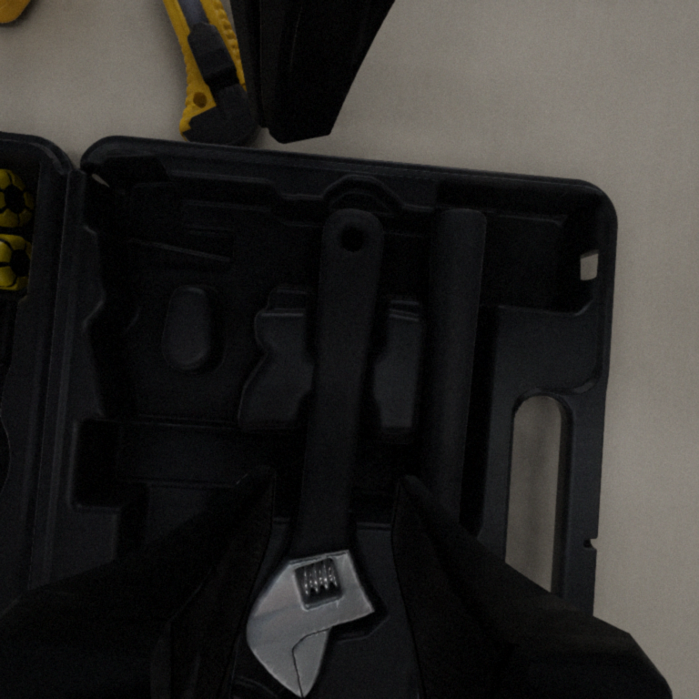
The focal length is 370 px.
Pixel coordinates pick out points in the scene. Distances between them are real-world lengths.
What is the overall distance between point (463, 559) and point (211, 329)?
0.406 feet

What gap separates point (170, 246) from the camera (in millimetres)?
169

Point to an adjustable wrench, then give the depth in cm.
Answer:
[287, 620], 14.3 cm

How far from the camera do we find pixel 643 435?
0.18 m

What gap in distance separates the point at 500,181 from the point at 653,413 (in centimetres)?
13.5

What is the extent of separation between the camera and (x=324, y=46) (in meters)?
0.09

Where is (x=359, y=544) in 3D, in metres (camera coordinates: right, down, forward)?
(0.004, 0.077, 0.147)

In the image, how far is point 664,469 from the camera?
181mm

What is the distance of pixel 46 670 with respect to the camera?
4.2cm

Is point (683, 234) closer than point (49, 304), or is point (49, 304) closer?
point (49, 304)

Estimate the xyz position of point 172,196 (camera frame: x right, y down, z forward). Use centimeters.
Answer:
(-8.0, -7.0, 16.9)

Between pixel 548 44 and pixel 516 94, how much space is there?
0.099 ft

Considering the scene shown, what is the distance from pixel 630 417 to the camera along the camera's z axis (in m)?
0.18

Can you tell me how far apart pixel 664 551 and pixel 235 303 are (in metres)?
0.23

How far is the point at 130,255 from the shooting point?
0.16 m

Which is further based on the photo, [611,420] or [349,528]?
[611,420]

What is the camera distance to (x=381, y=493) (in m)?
0.17
